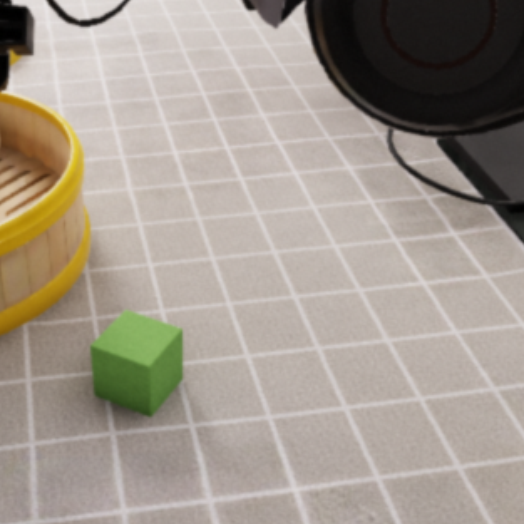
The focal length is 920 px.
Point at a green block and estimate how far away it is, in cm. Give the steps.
Location: (128, 380)
Endpoints: (121, 406), (151, 318)
Size in pixels = √((151 - 121)² + (406 - 318)²) = 93 px
True size ≈ 4.7 cm
Distance from the camera = focal length × true size / size in pixels = 920 × 4.7 / 93 = 46.5 cm
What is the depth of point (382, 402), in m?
0.461
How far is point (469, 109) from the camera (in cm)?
20.8
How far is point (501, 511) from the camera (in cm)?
40.4
